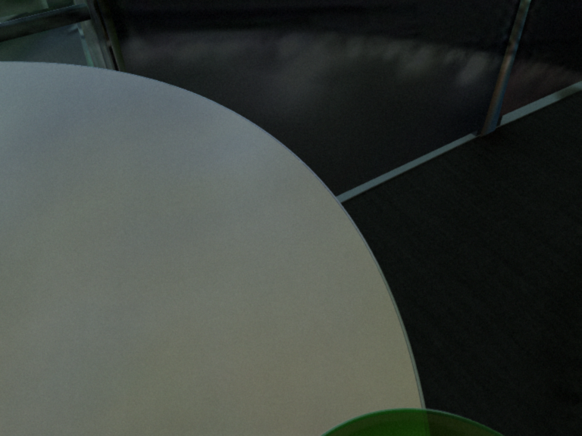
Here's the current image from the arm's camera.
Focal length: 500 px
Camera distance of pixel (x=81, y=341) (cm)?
Approximately 36.4 cm
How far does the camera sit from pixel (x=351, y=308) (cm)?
Approximately 38.1 cm
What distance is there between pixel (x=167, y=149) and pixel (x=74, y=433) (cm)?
Approximately 28.8 cm
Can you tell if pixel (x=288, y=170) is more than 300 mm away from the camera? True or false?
True
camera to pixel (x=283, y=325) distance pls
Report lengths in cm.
Approximately 37.1 cm
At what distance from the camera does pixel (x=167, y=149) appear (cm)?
Approximately 51.8 cm
